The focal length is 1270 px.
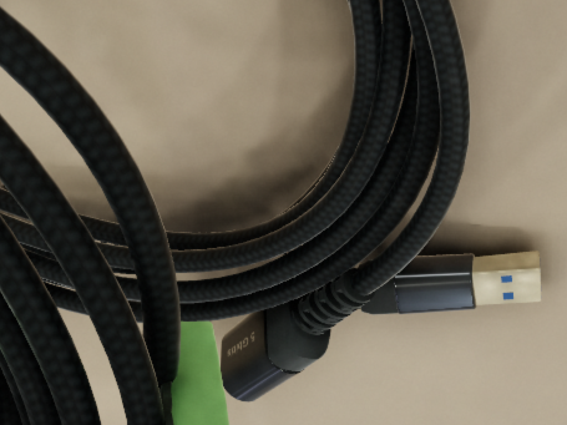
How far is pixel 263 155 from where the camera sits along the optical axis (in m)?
0.26

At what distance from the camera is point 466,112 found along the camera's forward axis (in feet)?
0.68

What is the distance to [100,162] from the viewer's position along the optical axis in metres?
0.13

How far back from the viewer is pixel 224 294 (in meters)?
0.25

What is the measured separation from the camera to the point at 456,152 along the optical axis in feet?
0.69

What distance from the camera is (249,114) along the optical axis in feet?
0.82

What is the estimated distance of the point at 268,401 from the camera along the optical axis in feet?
1.02

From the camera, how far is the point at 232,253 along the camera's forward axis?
25.1cm

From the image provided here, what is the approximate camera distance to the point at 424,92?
0.21m
